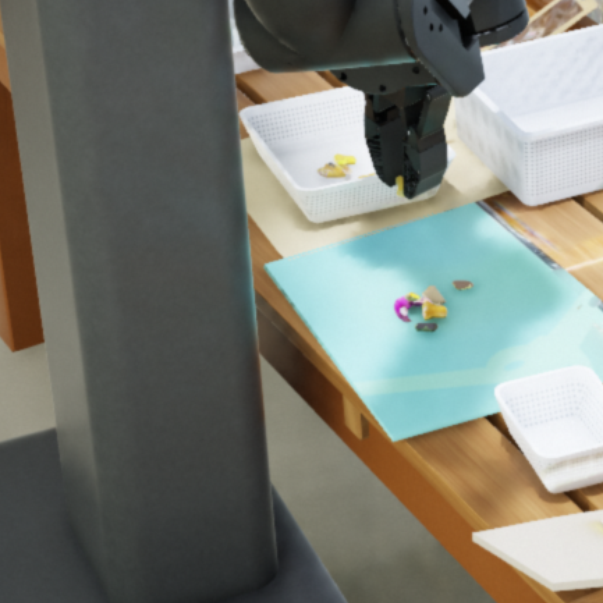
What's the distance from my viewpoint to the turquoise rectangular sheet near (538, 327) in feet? The camera sees the turquoise rectangular sheet near (538, 327) at a depth of 7.3 feet.
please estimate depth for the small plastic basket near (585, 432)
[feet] The camera sees the small plastic basket near (585, 432) at a depth of 6.9 feet.
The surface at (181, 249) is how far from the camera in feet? The surface at (181, 249) appears at a camera distance of 6.9 feet.
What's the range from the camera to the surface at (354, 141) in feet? The depth at the surface at (354, 141) is 8.2 feet.
